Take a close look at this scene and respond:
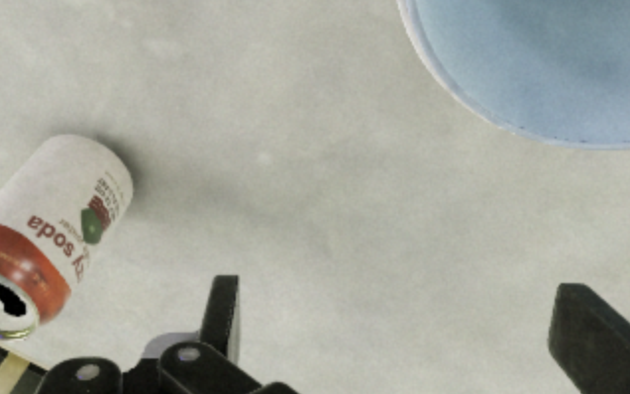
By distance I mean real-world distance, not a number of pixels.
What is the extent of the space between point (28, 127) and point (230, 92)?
14.1 cm

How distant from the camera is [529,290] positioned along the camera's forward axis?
0.381 m

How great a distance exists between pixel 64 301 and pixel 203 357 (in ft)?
0.693

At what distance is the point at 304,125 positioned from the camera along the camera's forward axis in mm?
326

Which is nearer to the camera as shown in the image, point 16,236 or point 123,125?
point 16,236

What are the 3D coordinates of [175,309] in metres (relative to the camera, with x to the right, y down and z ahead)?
(-0.112, 0.091, 0.444)

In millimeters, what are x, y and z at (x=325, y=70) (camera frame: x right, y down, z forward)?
(5, -67, 304)

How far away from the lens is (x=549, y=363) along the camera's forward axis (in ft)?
1.383

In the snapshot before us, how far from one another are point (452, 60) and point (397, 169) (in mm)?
125

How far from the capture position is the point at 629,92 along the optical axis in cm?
23.1

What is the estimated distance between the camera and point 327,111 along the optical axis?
319mm

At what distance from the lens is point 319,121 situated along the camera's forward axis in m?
0.323

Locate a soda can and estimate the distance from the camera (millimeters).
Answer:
(24, 292), 263 millimeters

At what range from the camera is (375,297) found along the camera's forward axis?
0.404 meters

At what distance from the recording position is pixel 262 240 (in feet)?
1.263

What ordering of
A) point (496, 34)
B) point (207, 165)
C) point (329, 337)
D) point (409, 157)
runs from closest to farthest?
point (496, 34) < point (409, 157) < point (207, 165) < point (329, 337)

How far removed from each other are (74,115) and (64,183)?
56 mm

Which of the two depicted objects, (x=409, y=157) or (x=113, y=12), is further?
(x=409, y=157)
